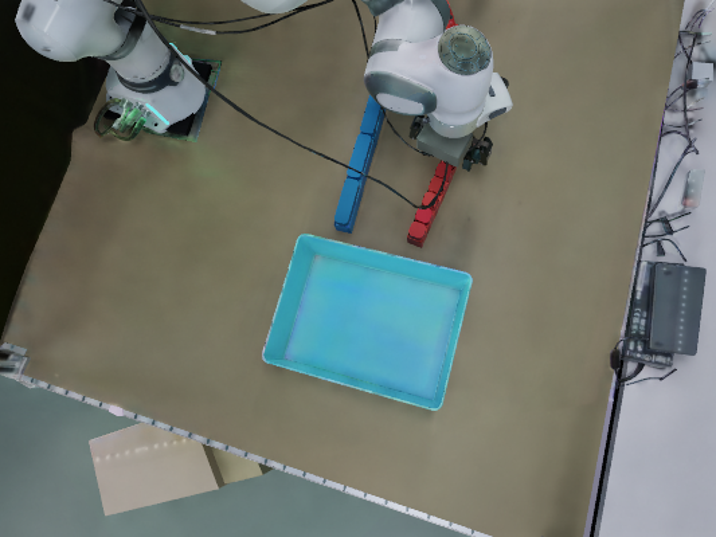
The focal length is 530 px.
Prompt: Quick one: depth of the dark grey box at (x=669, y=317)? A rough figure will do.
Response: 38 in

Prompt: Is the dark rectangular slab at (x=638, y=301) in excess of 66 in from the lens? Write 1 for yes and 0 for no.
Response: 0

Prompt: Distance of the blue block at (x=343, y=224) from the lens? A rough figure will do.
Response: 40 in

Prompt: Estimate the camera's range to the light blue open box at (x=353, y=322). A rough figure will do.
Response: 40 in

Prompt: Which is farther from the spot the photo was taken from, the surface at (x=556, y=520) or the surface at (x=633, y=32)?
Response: the surface at (x=633, y=32)

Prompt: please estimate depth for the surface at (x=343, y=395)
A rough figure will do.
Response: 39 in

